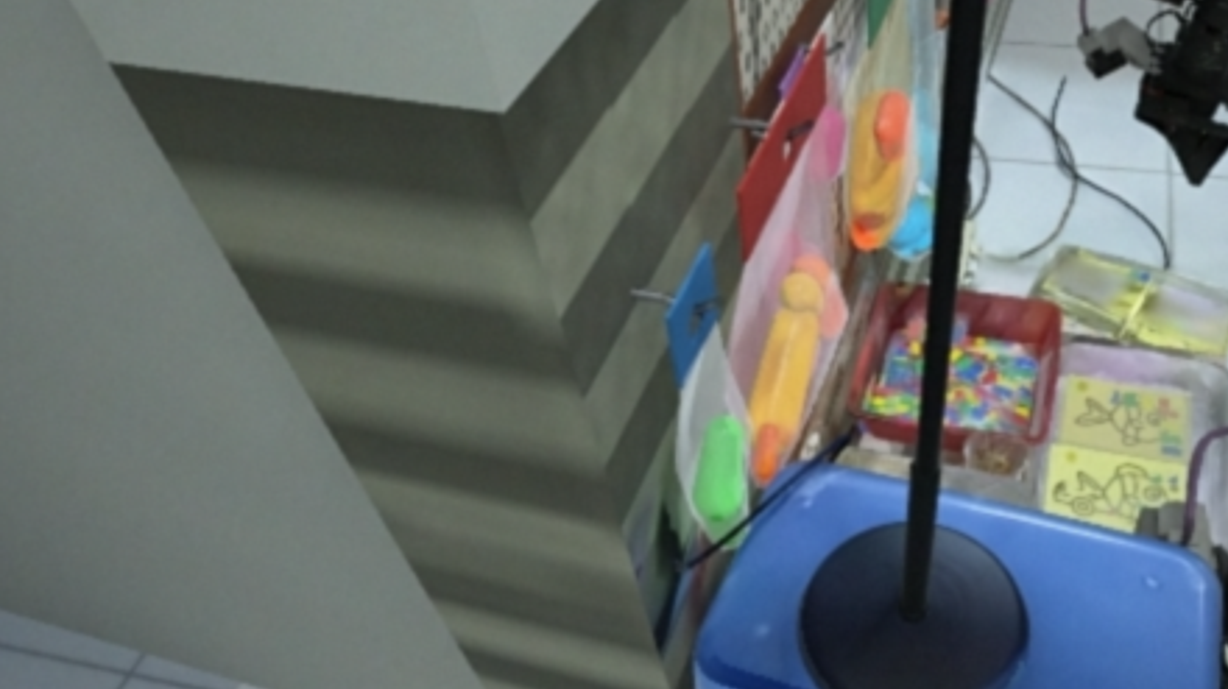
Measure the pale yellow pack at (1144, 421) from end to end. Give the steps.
Physical span ≈ 12.5 cm
Edge pixels: (1058, 409), (1191, 428)
Span in pixels = √((1191 − 1058)² + (428 − 409)²) = 134 px
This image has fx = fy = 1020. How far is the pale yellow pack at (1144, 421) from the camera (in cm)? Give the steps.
Distance from the camera = focal length × physical span ÷ span in pixels = 1020 × 12.5 ÷ 134 = 95.1 cm
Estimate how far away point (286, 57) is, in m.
0.318
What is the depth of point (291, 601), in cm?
94.5
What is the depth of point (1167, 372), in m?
1.036
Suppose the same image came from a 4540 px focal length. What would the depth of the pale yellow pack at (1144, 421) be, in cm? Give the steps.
Distance from the camera = focal length × physical span ÷ span in pixels = 4540 × 12.5 ÷ 134 = 423.5 cm
